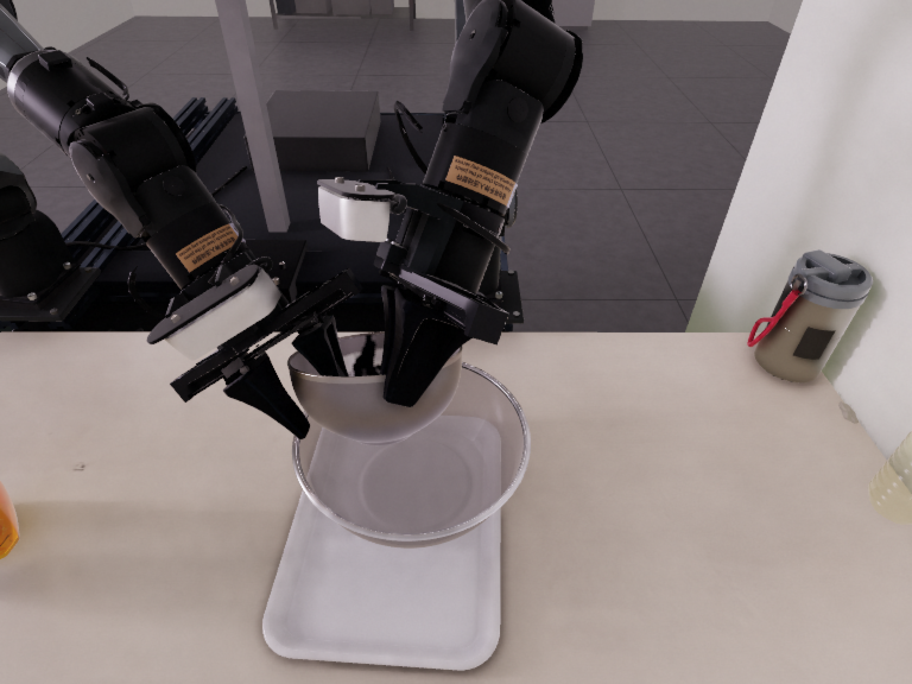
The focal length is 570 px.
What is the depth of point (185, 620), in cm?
48.2
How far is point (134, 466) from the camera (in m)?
0.601
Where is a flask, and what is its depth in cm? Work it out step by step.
Location: (831, 302)
Endpoints: (771, 375), (843, 256)
Apparent size = √((843 - 771)² + (375 - 256)²) = 139 px
Physical size ≈ 15.7 cm
Distance from the camera = focal length · physical size / apparent size = 570 · 15.7 / 139 = 64.4 cm
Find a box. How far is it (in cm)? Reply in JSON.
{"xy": [325, 115], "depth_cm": 116.3}
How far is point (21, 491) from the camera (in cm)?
57.7
